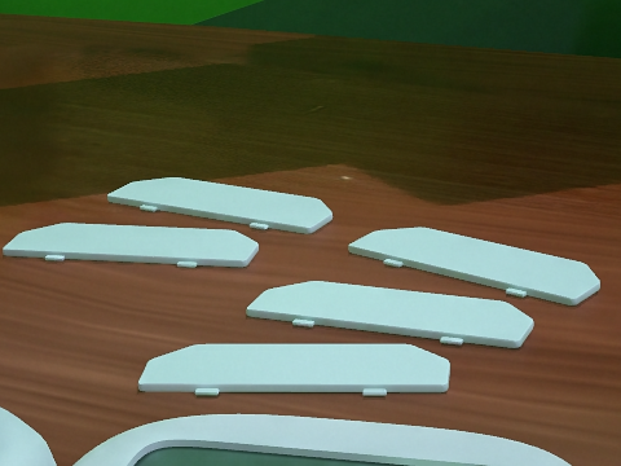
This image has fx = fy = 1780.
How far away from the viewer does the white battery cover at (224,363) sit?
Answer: approx. 0.304 m
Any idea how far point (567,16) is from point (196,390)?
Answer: approx. 0.546 m
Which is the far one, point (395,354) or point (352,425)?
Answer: point (395,354)
